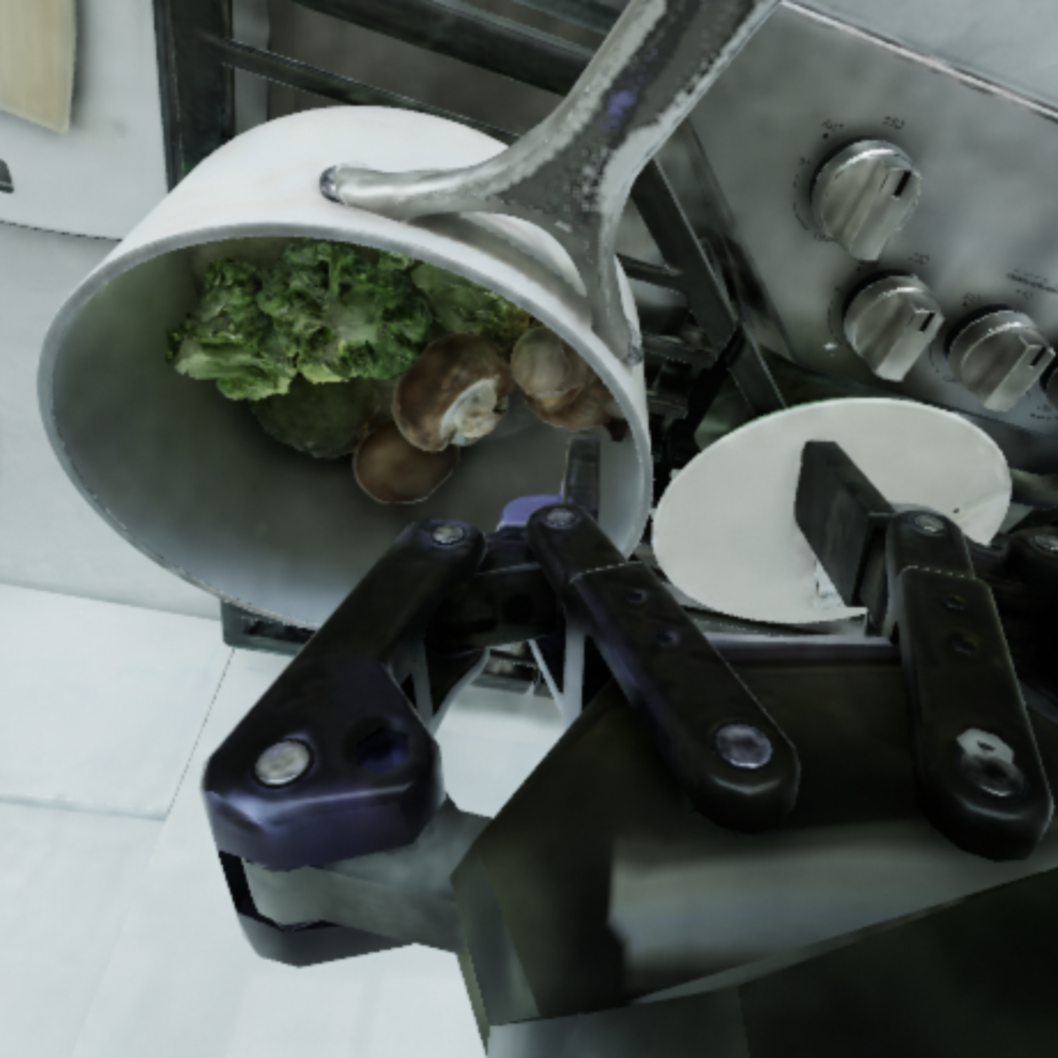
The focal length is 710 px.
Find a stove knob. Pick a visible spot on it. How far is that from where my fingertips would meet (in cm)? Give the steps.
Where the fingertips would meet: at (699, 467), depth ~ 17.3 cm
Stove knob: at (893, 313), depth ~ 33.1 cm
Forward = object depth - fingertip depth = 33.1 - 17.3 = 15.8 cm
Right of the fingertips ~ 11.6 cm
Down from the fingertips ~ -6.9 cm
Distance = sqrt(forward**2 + right**2 + down**2) = sqrt(15.8**2 + 11.6**2 + (-6.9)**2) = 20.8 cm
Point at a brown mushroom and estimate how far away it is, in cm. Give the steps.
Location: (442, 415)
Edges: (411, 441), (499, 346)
Span in pixels = sqrt((499 - 411)**2 + (441 - 346)**2) = 129 px
Actual span ~ 5.5 cm
Distance = focal length * actual span / span in pixels = 710 * 5.5 / 129 = 30.3 cm
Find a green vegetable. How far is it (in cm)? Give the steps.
Location: (238, 371)
Edges: (205, 269), (239, 397)
Span in pixels = sqrt((239 - 205)**2 + (397 - 269)**2) = 132 px
Actual span ~ 5.2 cm
Distance = focal length * actual span / span in pixels = 710 * 5.2 / 132 = 28.0 cm
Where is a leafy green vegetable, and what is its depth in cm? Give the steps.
Location: (364, 307)
Edges: (312, 381), (370, 262)
Span in pixels = sqrt((370 - 312)**2 + (381 - 262)**2) = 132 px
Actual span ~ 5.3 cm
Distance = focal length * actual span / span in pixels = 710 * 5.3 / 132 = 28.5 cm
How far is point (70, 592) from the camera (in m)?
0.580
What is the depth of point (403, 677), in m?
0.097
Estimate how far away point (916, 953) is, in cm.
4.0
